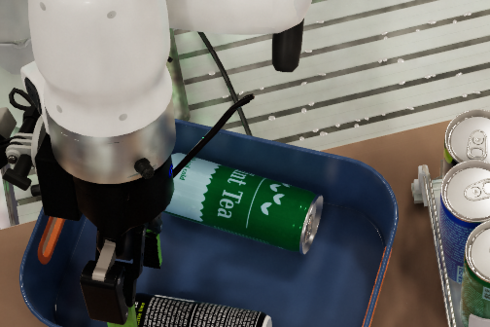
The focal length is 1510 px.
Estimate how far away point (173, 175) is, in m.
1.133
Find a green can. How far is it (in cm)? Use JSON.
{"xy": [220, 185], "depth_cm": 125.0}
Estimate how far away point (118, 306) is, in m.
1.105
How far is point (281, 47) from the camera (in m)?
1.103
